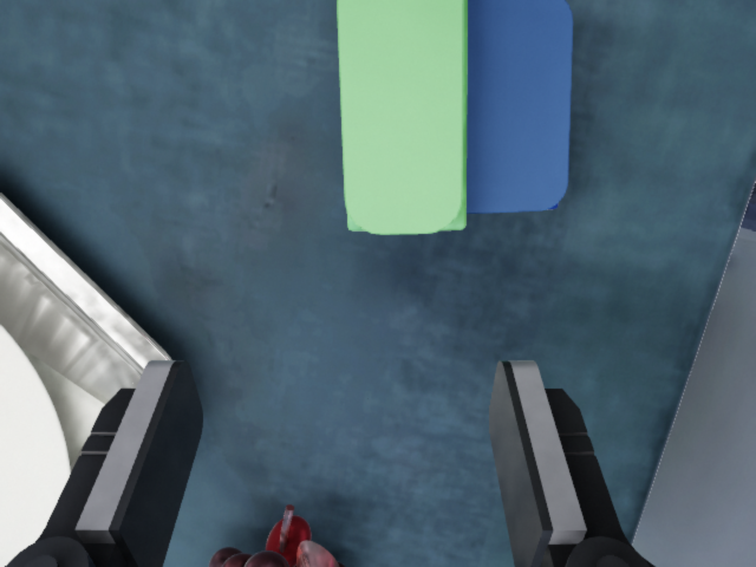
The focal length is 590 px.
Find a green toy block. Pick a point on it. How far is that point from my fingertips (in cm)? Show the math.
Where the fingertips would meet: pixel (344, 392), depth ≈ 12.2 cm
Green toy block: pixel (384, 123), depth ≈ 13.3 cm
Ahead = object depth − fingertip depth = 13.3 − 12.2 = 1.1 cm
Right of the fingertips ≈ 0.9 cm
Down from the fingertips ≈ -5.9 cm
Straight-line distance = √(ahead² + right² + down²) = √(1.1² + 0.9² + (-5.9)²) = 6.1 cm
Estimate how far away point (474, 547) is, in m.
0.27
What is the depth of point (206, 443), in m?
0.26
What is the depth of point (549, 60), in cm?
16.2
